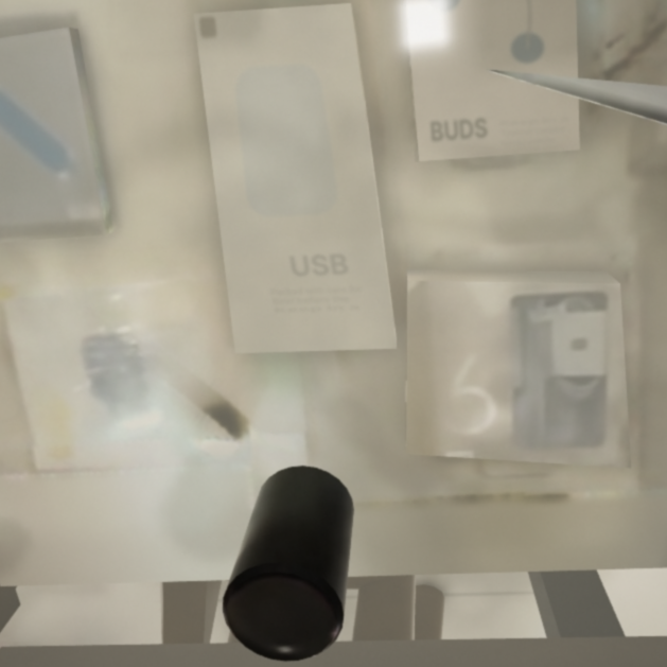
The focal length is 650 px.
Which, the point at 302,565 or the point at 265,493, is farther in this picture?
the point at 265,493

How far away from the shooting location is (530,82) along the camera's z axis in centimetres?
10.3

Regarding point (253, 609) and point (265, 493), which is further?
point (265, 493)

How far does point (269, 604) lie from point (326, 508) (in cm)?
2.2

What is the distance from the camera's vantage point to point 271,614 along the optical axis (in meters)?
0.110

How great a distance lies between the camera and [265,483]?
137mm

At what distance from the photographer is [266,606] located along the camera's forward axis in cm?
11.0

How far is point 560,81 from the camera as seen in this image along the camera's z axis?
0.103 meters

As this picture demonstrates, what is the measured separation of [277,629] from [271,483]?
0.099ft

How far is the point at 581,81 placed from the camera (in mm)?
102

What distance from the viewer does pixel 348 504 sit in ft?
0.439

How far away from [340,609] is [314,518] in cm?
1.7

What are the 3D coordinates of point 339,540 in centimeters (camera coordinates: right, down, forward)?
(0.1, 3.8, 12.1)

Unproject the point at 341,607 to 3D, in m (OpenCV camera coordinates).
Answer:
(0.001, 0.046, 0.110)

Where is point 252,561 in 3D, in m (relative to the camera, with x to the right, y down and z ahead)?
(-0.014, 0.038, 0.110)

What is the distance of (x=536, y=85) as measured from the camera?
10.5 centimetres

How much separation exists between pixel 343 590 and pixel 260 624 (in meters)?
0.015

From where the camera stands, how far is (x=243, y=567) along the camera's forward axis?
0.362 ft
